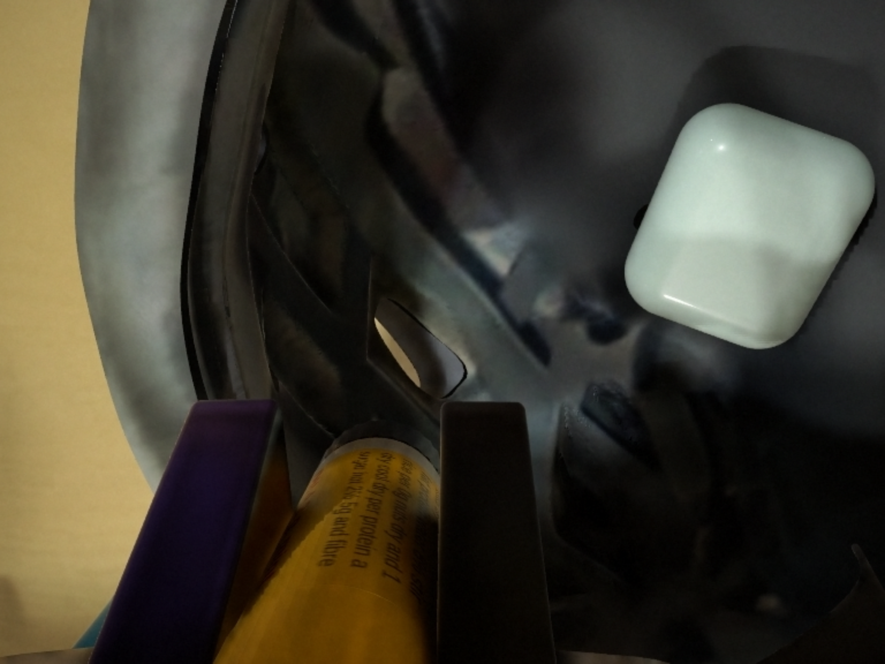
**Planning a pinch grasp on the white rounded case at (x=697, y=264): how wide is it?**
~4.3cm.

